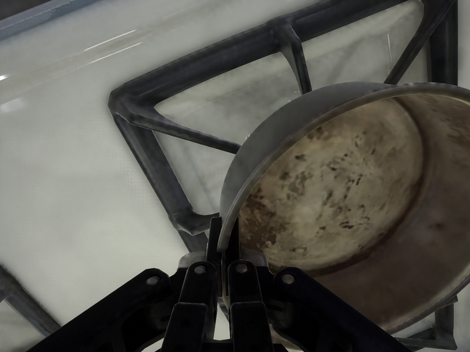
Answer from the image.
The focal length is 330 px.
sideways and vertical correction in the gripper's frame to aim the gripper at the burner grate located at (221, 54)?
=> 0.004 meters left / 0.081 meters up
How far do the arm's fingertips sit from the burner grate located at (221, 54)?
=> 0.121 meters
